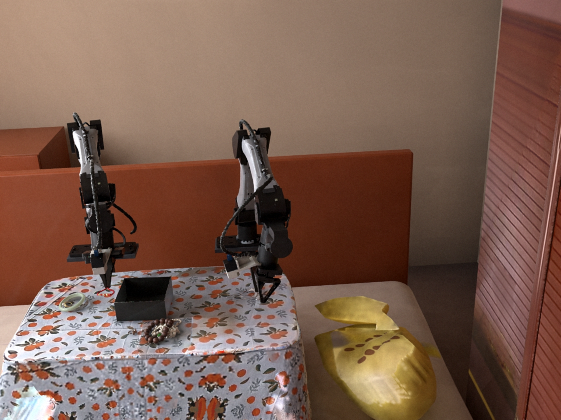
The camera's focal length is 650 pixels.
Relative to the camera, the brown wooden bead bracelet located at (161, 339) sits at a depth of 5.2 ft.
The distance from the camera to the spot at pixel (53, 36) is 9.7 ft.
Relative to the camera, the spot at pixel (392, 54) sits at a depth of 10.2 ft.
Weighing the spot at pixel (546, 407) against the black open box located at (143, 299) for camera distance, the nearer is the spot at pixel (546, 407).
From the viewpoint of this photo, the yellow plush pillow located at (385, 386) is 5.1 ft away.
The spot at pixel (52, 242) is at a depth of 7.6 ft.
